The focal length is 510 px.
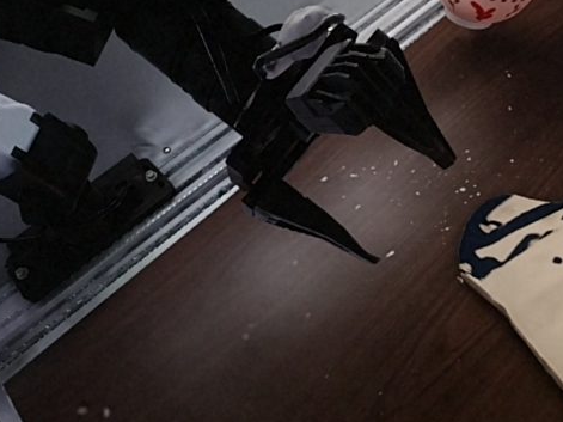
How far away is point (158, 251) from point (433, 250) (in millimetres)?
296

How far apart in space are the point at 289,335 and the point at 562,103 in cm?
38.6

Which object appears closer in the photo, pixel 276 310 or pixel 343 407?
pixel 343 407

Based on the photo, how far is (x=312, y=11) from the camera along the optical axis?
0.233 m

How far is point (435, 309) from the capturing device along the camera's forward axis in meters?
0.466

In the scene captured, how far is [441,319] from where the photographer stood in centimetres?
46.0

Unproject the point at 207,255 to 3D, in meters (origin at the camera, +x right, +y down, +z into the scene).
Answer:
(-0.079, 0.047, 0.541)

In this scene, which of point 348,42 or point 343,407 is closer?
point 348,42

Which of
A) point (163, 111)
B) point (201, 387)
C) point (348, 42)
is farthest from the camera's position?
point (163, 111)

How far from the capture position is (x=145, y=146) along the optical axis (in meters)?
0.641

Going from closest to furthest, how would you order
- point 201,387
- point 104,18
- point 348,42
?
point 348,42 < point 104,18 < point 201,387

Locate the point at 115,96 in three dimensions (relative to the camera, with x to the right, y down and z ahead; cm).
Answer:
(-22.9, -15.8, 70.5)

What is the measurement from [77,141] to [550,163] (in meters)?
0.467

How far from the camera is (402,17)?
690 millimetres

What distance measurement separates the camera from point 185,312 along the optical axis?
1.671ft

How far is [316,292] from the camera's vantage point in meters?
0.496

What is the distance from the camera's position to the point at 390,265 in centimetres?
49.7

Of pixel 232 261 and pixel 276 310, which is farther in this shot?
pixel 232 261

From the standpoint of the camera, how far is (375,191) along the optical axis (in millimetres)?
546

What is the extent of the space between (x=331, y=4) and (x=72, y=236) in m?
0.468

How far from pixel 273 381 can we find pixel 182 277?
14.8 cm

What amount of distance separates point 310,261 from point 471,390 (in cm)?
18.6

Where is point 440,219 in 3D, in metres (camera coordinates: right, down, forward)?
(0.159, 0.009, 0.515)
